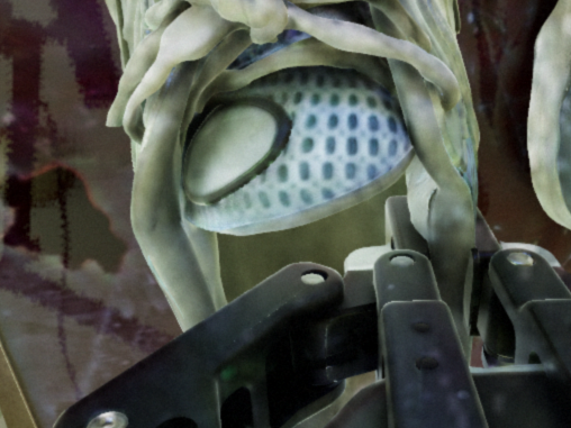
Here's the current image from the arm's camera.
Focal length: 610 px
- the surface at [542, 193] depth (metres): 0.25
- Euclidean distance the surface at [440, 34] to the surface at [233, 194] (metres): 0.05
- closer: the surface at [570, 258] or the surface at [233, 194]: surface at [233, 194]
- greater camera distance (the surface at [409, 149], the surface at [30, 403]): surface at [30, 403]
